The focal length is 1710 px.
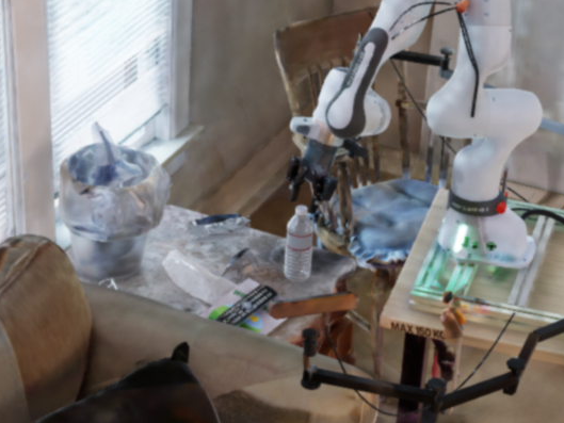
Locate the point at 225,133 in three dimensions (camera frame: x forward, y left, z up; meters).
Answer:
(5.233, 0.173, 0.238)

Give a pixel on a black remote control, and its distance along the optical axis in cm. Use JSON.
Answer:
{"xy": [240, 312], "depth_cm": 394.5}

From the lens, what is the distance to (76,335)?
361.6cm

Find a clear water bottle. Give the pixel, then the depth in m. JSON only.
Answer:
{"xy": [295, 225], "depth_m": 4.069}

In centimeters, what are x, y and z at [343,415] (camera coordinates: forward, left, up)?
(352.7, -12.8, -42.0)

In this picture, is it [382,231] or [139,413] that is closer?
[139,413]

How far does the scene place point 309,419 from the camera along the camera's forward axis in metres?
3.518

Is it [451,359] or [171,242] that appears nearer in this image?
[451,359]

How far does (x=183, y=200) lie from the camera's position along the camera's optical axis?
5.146 m

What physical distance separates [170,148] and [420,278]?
119.5 centimetres

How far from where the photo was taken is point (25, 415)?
346.7cm

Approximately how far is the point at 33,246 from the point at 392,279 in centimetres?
168.5

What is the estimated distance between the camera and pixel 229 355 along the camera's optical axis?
11.880ft

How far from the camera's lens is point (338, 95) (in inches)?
151.69

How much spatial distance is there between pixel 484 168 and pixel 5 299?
1092 millimetres

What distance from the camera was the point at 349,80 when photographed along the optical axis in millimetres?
3842

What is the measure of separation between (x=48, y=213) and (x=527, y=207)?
3.878 ft

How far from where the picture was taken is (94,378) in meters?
3.673

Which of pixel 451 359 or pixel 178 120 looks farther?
pixel 178 120
